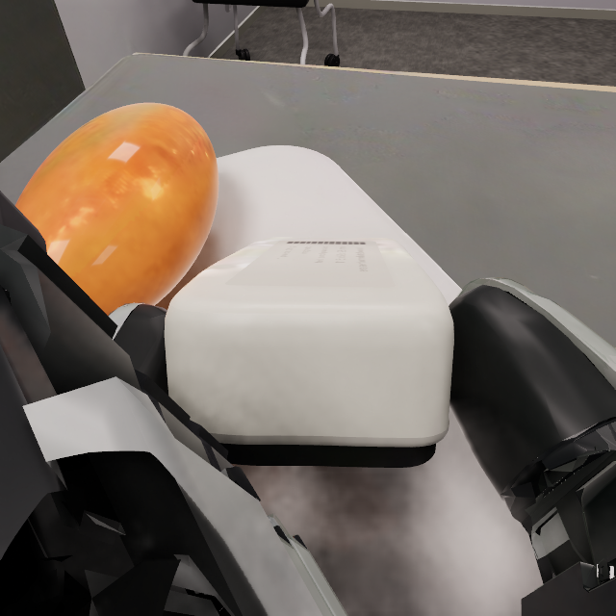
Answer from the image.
depth reading for the spot at (248, 404) (cm) ... 8.1
the office chair at (298, 4) depth estimate (cm) ... 169.5
distance to the spot at (554, 95) minus distance to the spot at (442, 259) (cm) ... 16.0
the spot at (292, 251) range from camera (cm) ... 14.0
z offset the spot at (392, 97) from the spot at (25, 404) (cm) ... 48.7
depth to the spot at (178, 316) (cm) ... 8.2
3D dist the office chair at (298, 4) to the spot at (292, 251) (cm) ... 185.7
